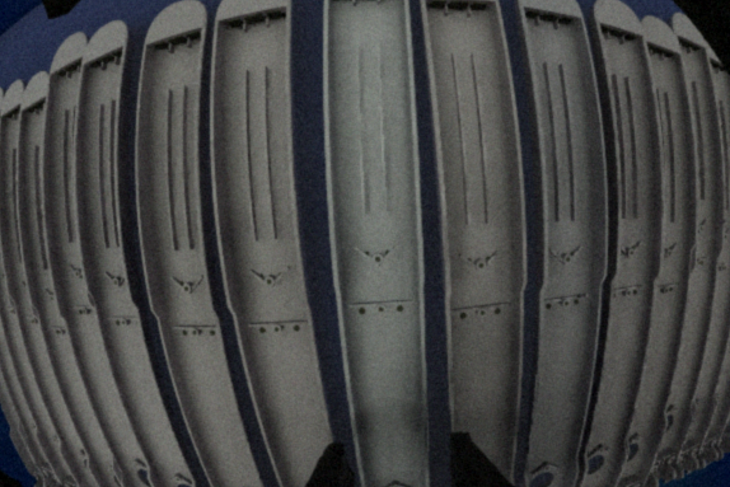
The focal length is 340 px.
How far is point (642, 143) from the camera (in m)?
0.11
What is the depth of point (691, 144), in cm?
10.8
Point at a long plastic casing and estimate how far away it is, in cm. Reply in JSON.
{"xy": [103, 389], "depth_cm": 11.2}
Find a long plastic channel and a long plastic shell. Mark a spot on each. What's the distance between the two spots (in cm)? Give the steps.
Long plastic channel: at (364, 3), depth ≈ 9.7 cm
Long plastic shell: at (660, 60), depth ≈ 10.6 cm
Difference across the image ≈ 13.2 cm
Depth difference = 10.6 − 9.7 = 0.9 cm
Distance = √(difference across the image² + depth difference²) = √(13.2² + 0.9²) = 13.2 cm
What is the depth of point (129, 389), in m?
0.11
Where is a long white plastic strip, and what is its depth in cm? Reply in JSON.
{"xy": [556, 66], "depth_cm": 10.6}
